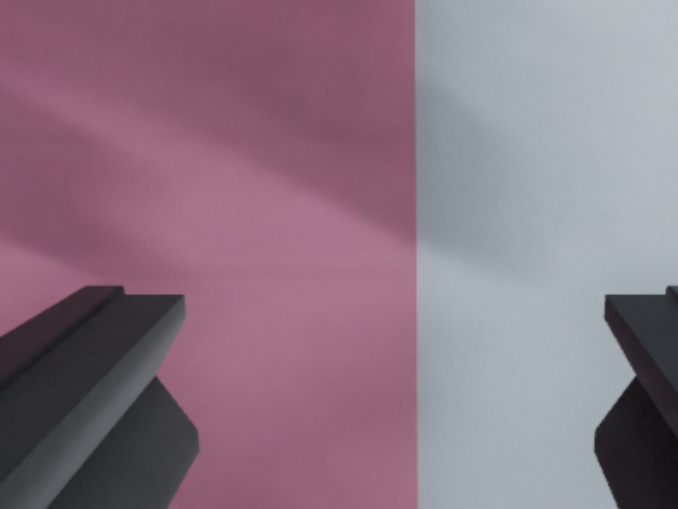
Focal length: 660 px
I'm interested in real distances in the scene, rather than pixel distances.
Find the distance between the spot at pixel x=101, y=194 and the spot at pixel x=7, y=323.

3 centimeters

Check the photo: how much farther is the spot at pixel x=574, y=101 than the spot at pixel x=175, y=321?

2 centimeters

What's the additional depth of the spot at pixel x=7, y=323 compared with the spot at pixel x=53, y=13?

3 centimeters

